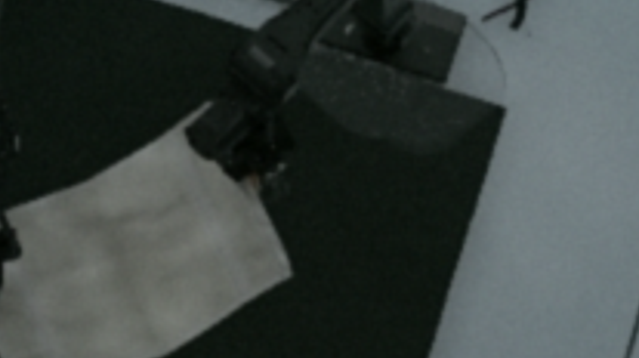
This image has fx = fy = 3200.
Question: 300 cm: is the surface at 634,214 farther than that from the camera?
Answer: yep

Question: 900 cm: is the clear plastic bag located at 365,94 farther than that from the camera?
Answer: nope

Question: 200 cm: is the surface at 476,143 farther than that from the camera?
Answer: yep

